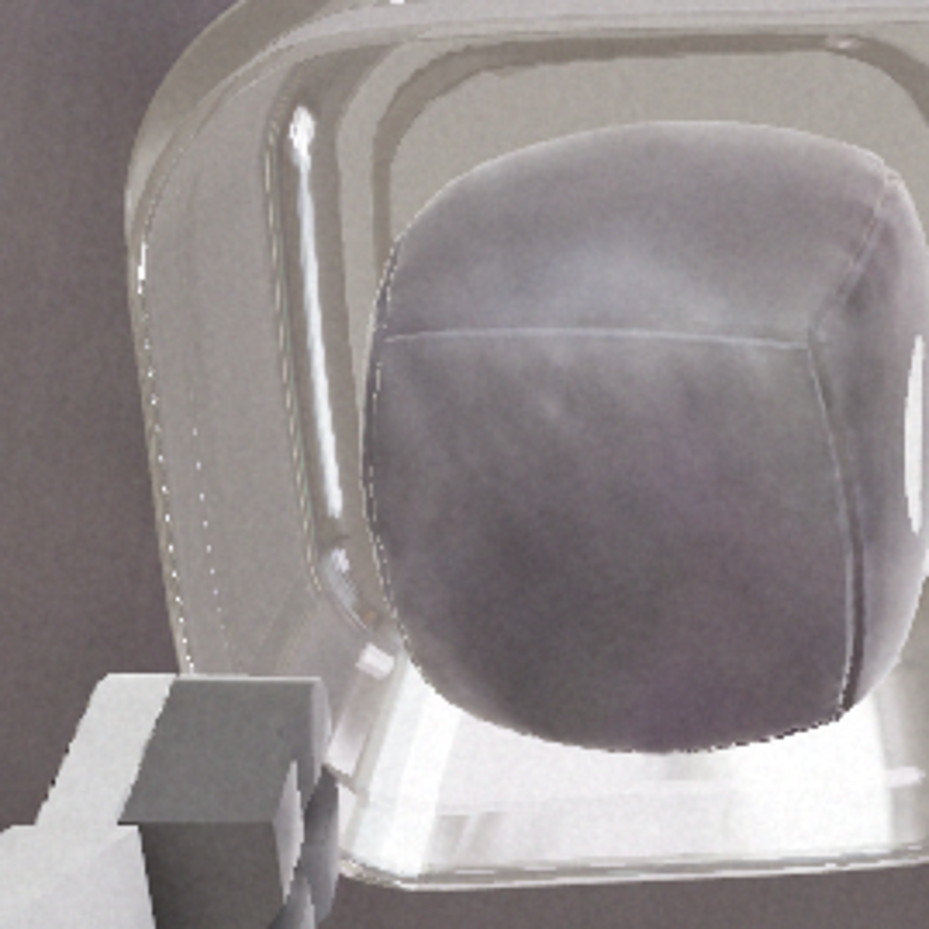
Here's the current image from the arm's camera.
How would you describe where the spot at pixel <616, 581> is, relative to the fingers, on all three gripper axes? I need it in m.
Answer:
0.003 m to the left, then 0.004 m up, then 0.014 m forward
